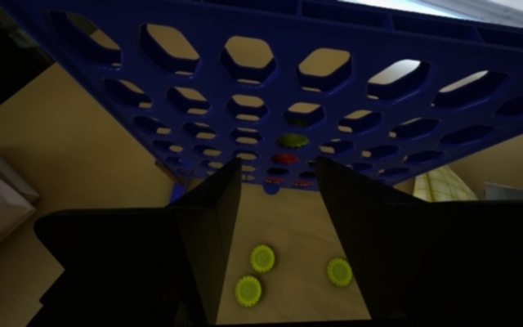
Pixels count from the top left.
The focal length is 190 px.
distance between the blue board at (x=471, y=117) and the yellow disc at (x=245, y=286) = 260 millimeters.
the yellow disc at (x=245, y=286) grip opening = 32 millimeters.
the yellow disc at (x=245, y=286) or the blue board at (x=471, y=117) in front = The blue board.
